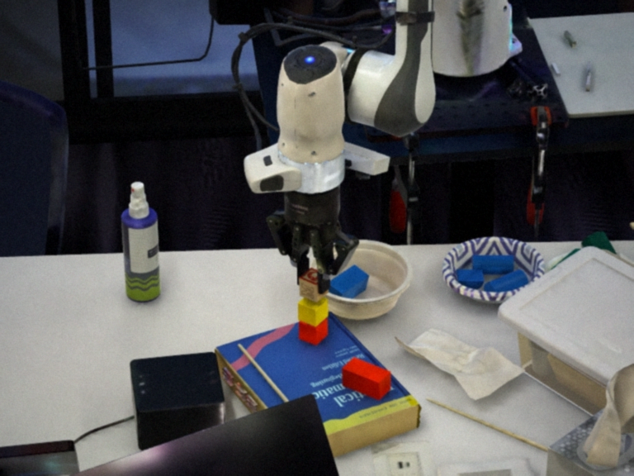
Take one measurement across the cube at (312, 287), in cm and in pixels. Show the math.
Physical size ≈ 4.1 cm
Endpoints: (302, 275), (321, 298)
Size in pixels = sqrt((321 - 302)^2 + (298 - 275)^2) = 30 px
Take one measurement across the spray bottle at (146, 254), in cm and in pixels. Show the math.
Physical size ≈ 5.0 cm
Endpoints: (123, 256), (159, 254)
Size in pixels = sqrt((159 - 123)^2 + (256 - 254)^2) = 36 px
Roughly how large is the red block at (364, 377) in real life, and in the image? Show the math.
Physical size ≈ 7.0 cm
Endpoints: (341, 368), (390, 388)
Size in pixels = sqrt((390 - 341)^2 + (388 - 368)^2) = 53 px
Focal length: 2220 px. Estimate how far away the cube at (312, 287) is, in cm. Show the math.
Distance from the camera = focal length * physical size / size in pixels = 2220 * 4.1 / 30 = 303.4 cm
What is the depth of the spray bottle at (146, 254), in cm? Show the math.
Distance from the camera = focal length * physical size / size in pixels = 2220 * 5.0 / 36 = 308.3 cm
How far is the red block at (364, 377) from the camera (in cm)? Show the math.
Distance from the camera = focal length * physical size / size in pixels = 2220 * 7.0 / 53 = 293.2 cm
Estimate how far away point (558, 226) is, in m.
4.70
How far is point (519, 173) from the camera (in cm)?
487.1
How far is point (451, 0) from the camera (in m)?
3.29
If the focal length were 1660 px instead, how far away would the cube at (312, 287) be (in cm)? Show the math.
Distance from the camera = focal length * physical size / size in pixels = 1660 * 4.1 / 30 = 226.9 cm
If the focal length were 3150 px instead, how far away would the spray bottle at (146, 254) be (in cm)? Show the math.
Distance from the camera = focal length * physical size / size in pixels = 3150 * 5.0 / 36 = 437.5 cm
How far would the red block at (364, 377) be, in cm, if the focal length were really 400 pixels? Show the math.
Distance from the camera = focal length * physical size / size in pixels = 400 * 7.0 / 53 = 52.8 cm
